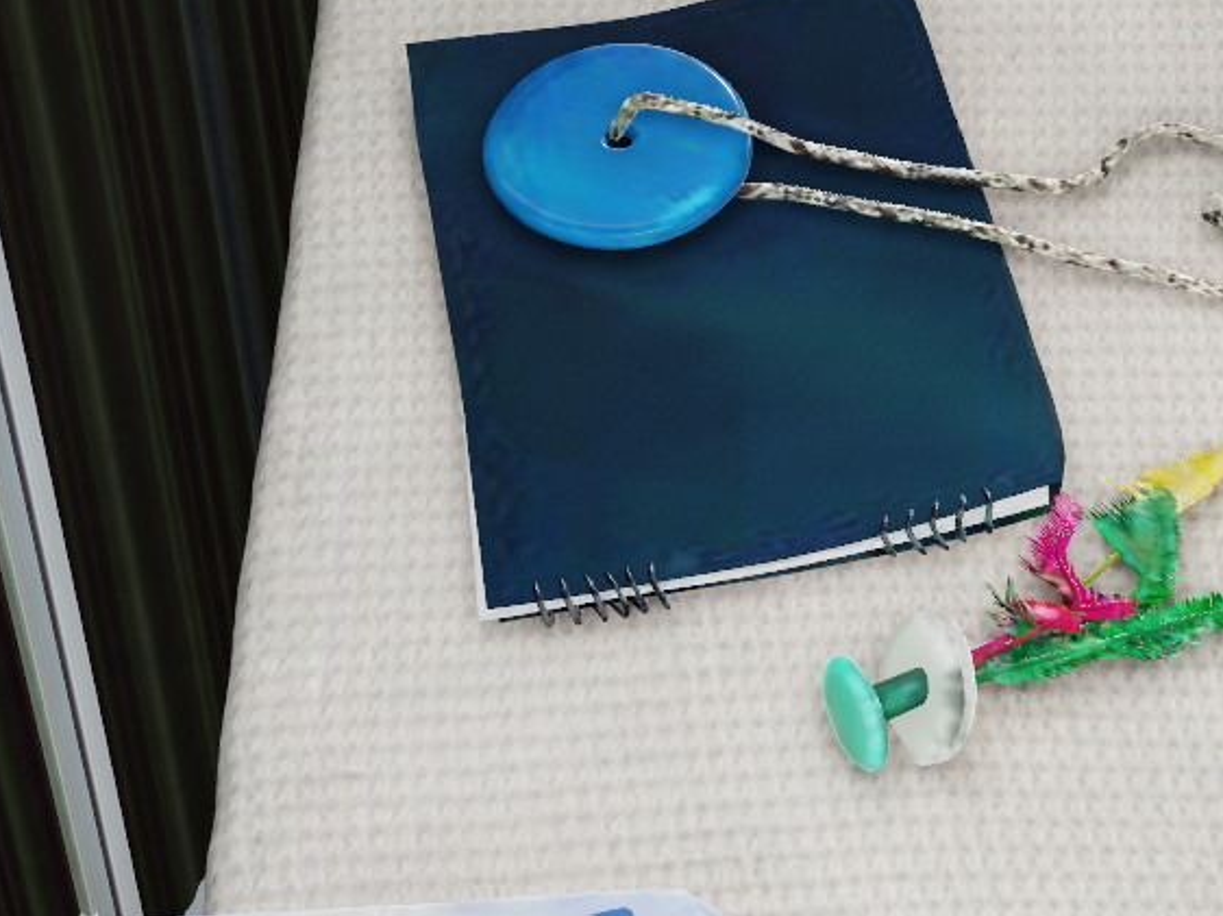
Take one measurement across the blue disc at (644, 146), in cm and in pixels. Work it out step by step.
True size ≈ 10.2 cm
Edge pixels: (483, 146), (752, 146)
Size in pixels = 752 - 483 = 269 px
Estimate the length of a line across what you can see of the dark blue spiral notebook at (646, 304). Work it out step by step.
True size ≈ 20.2 cm
Edge pixels: (452, 343), (980, 238)
Size in pixels = √((980 - 452)² + (343 - 238)²) = 538 px
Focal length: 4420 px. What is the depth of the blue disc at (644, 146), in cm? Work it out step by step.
Distance = focal length · true size / size in pixels = 4420 · 10.2 / 269 = 167.6 cm
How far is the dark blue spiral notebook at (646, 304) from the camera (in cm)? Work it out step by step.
Distance = focal length · true size / size in pixels = 4420 · 20.2 / 538 = 166.0 cm
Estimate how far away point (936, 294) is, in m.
1.638
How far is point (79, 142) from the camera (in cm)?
201.3
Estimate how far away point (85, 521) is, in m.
2.119
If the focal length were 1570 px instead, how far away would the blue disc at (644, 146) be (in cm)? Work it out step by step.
Distance = focal length · true size / size in pixels = 1570 · 10.2 / 269 = 59.5 cm
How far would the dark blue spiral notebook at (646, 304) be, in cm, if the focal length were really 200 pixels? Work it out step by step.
Distance = focal length · true size / size in pixels = 200 · 20.2 / 538 = 7.5 cm
